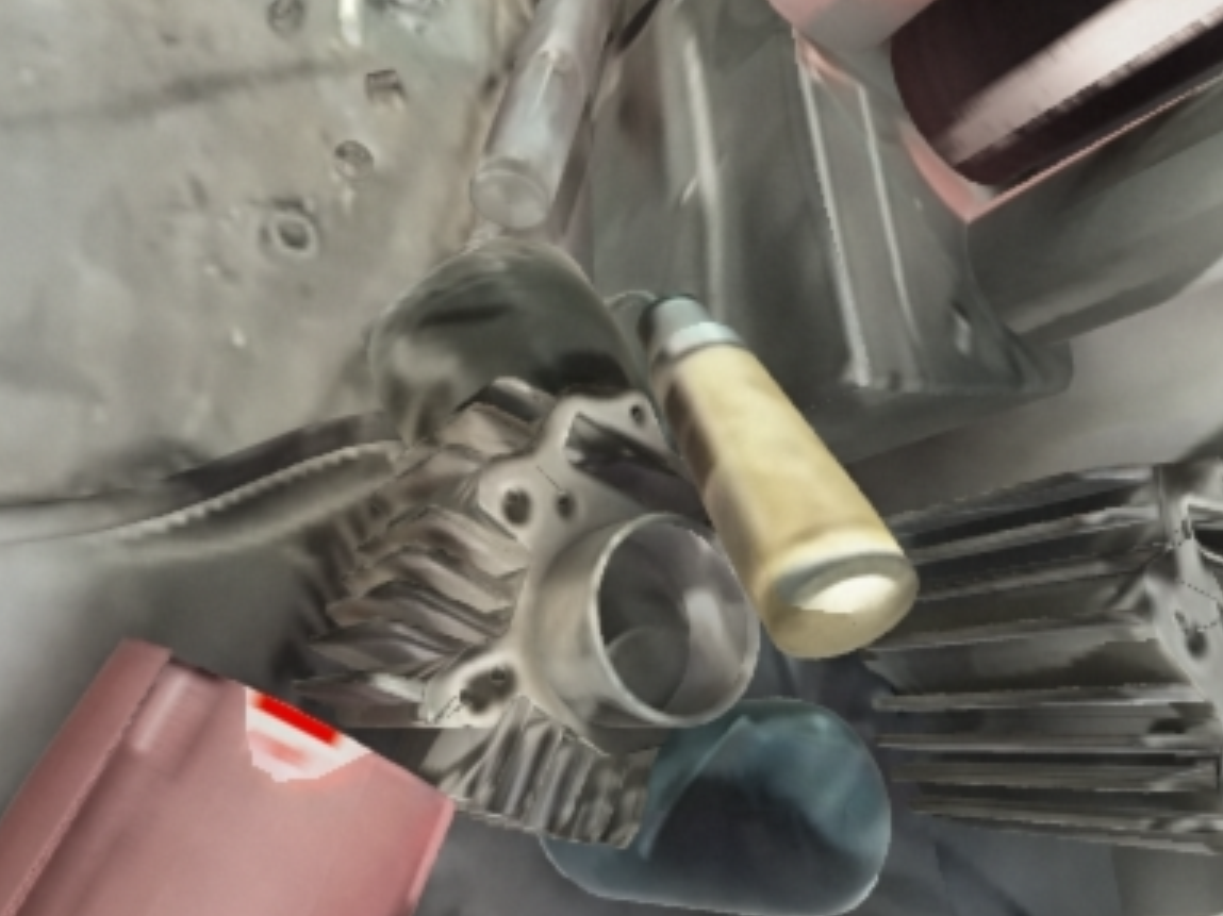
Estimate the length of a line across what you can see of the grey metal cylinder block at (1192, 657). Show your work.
True span ≈ 8.3 cm
Edge pixels: (1177, 459), (1207, 855)
Span in the image = √((1207 - 1177)² + (855 - 459)²) = 397 px
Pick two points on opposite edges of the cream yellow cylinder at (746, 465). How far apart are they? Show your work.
True span ≈ 3.2 cm
Edge pixels: (699, 492), (811, 429)
Span in the image = √((811 - 699)² + (492 - 429)²) = 129 px
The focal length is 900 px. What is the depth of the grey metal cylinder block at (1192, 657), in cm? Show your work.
Distance from the camera = focal length × true span / span in the image = 900 × 8.3 / 397 = 18.8 cm
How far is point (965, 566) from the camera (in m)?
0.24
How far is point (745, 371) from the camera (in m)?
0.24
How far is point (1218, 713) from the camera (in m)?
0.19
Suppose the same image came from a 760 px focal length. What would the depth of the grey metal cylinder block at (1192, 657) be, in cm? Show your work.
Distance from the camera = focal length × true span / span in the image = 760 × 8.3 / 397 = 15.9 cm
